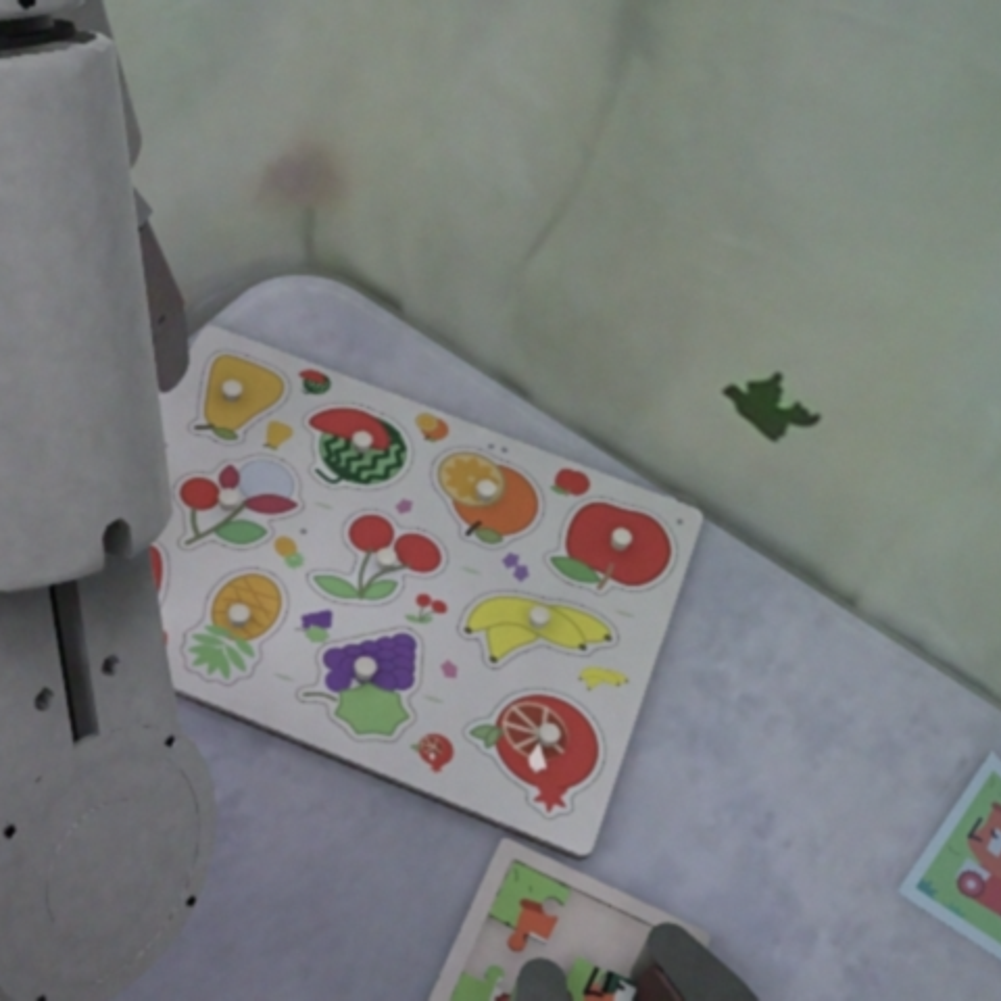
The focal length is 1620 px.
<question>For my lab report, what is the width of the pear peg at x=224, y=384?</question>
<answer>4.2 centimetres</answer>
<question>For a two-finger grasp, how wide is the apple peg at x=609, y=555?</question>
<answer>6.3 centimetres</answer>
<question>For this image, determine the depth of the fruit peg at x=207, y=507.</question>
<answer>84.1 centimetres</answer>
